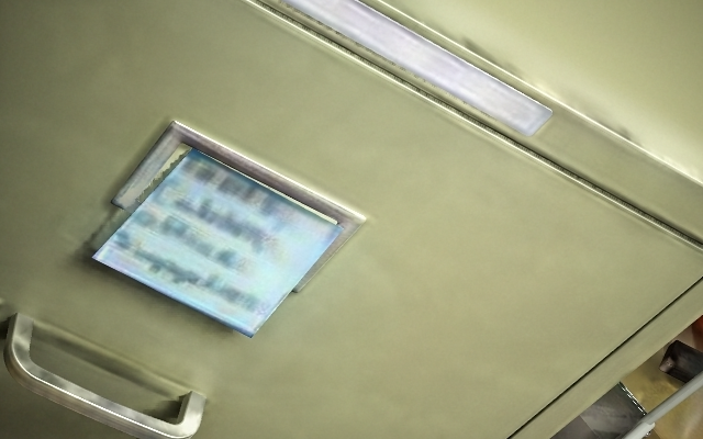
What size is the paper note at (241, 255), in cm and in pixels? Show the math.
Actual size ≈ 7.4 cm
Opposite edges: (142, 202), (296, 285)
Apparent size = sqrt((296 - 142)^2 + (285 - 202)^2) = 175 px
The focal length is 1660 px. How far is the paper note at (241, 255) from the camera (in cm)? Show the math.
Distance = focal length * actual size / apparent size = 1660 * 7.4 / 175 = 70.2 cm
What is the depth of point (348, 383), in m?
0.739
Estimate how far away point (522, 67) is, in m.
0.618
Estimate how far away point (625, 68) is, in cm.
66.1
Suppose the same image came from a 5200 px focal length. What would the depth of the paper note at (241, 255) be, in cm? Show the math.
Distance = focal length * actual size / apparent size = 5200 * 7.4 / 175 = 219.9 cm
